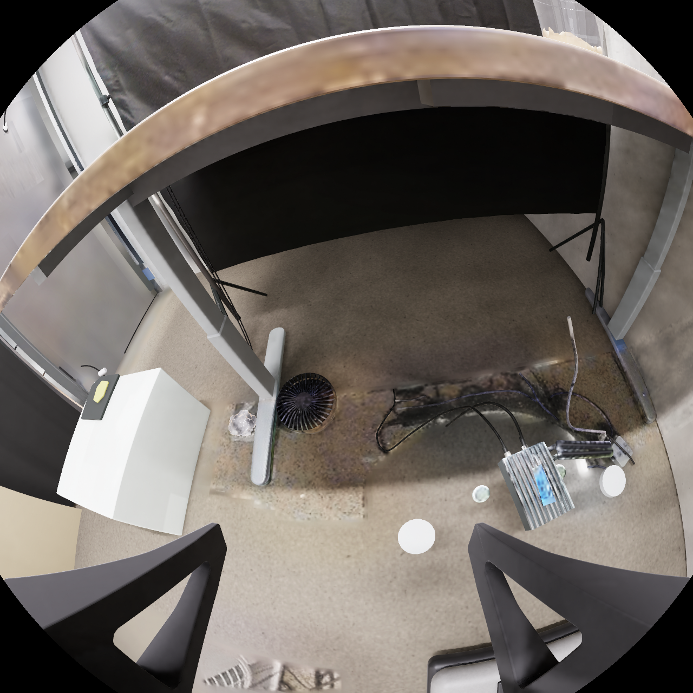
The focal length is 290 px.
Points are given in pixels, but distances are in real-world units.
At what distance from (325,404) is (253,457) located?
0.304m

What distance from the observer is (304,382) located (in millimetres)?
983

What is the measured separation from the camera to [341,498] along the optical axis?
0.759 meters

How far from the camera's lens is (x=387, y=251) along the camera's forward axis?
1.450 metres

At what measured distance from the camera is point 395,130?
63.0 centimetres

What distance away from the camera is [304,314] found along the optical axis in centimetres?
128.5

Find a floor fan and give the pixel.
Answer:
(304, 409)

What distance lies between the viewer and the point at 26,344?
77.7cm

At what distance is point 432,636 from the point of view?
17.40 inches

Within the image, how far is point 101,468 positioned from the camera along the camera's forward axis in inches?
24.25

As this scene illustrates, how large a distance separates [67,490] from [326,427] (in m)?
1.022

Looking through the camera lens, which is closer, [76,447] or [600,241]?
[76,447]

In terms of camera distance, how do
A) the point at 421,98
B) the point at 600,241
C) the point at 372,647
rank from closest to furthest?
the point at 421,98 < the point at 372,647 < the point at 600,241

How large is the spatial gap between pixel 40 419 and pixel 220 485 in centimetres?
108.3

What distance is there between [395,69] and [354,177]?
782 millimetres

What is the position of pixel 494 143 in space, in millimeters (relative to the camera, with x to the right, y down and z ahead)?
(448, -617, 633)

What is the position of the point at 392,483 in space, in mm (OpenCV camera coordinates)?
(134, 397, 755)

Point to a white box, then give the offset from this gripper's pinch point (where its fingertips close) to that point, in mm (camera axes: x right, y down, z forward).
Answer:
(133, 452), offset (-641, 251, 574)

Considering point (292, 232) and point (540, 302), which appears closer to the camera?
point (292, 232)
